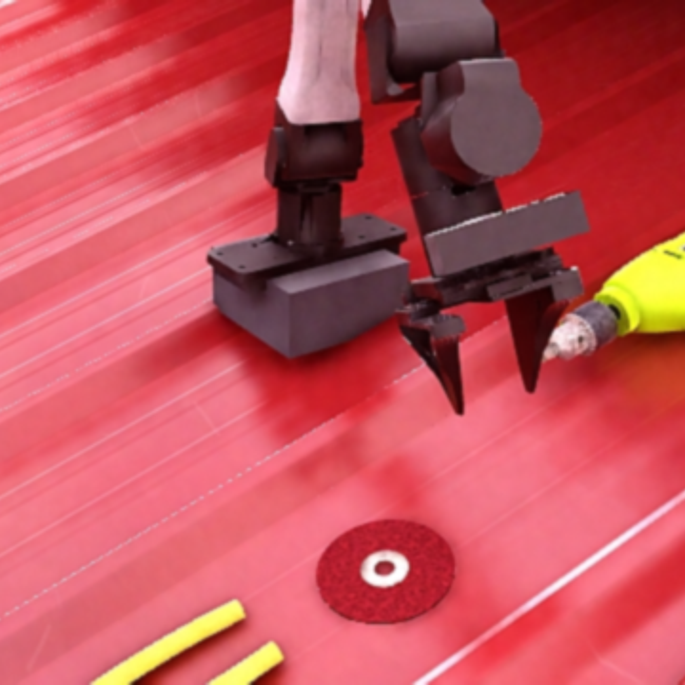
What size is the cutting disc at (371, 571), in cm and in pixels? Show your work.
Real size ≈ 10.4 cm
Opposite edges: (315, 571), (454, 571)
Apparent size = 454 − 315 = 139 px
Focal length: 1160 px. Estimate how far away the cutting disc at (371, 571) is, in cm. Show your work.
Distance from the camera = focal length × real size / apparent size = 1160 × 10.4 / 139 = 86.8 cm
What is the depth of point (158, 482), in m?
1.01
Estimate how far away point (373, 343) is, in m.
1.11
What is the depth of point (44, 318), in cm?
130.4
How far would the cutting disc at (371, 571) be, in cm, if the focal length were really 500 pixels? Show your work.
Distance from the camera = focal length × real size / apparent size = 500 × 10.4 / 139 = 37.4 cm
